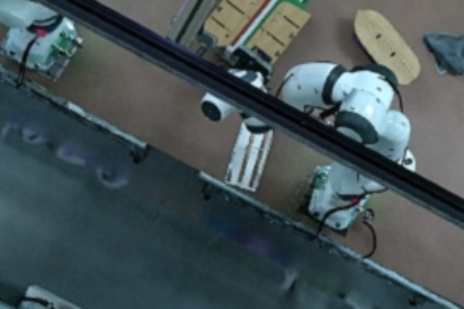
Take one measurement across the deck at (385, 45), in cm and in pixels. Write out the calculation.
True span ≈ 29.3 cm
Opposite edges: (357, 11), (412, 79)
Apparent span = √((412 - 357)² + (79 - 11)²) = 87 px
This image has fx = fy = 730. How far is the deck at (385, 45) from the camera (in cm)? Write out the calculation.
Depth = focal length · true span / apparent span = 730 · 29.3 / 87 = 245.9 cm
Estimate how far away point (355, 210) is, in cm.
237.9
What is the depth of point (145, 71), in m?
2.320
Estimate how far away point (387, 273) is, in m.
2.417
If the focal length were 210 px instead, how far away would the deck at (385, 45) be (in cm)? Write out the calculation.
Depth = focal length · true span / apparent span = 210 · 29.3 / 87 = 70.7 cm
